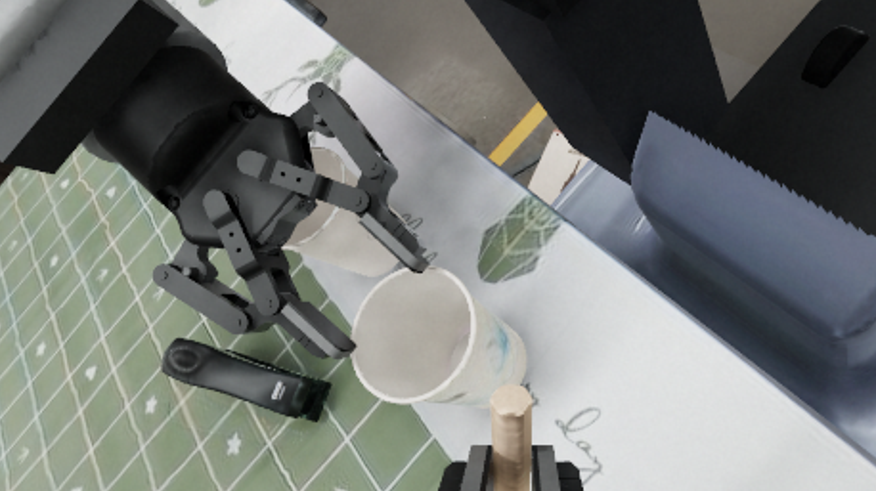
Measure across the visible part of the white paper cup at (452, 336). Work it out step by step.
True size ≈ 9.7 cm
Opposite edges: (352, 330), (522, 341)
Apparent size = √((522 - 352)² + (341 - 330)²) = 170 px
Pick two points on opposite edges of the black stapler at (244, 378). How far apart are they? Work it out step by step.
True size ≈ 12.1 cm
Opposite edges: (164, 352), (324, 404)
Apparent size = √((324 - 164)² + (404 - 352)²) = 168 px
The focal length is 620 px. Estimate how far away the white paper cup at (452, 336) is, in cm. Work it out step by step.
Distance from the camera = focal length × true size / apparent size = 620 × 9.7 / 170 = 35.4 cm
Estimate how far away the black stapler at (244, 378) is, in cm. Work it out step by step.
Distance from the camera = focal length × true size / apparent size = 620 × 12.1 / 168 = 44.7 cm
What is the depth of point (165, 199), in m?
0.322
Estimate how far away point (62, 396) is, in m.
0.572
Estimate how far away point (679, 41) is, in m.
0.592
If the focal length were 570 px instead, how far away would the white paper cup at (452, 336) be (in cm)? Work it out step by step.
Distance from the camera = focal length × true size / apparent size = 570 × 9.7 / 170 = 32.5 cm
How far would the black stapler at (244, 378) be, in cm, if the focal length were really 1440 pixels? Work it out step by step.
Distance from the camera = focal length × true size / apparent size = 1440 × 12.1 / 168 = 103.7 cm
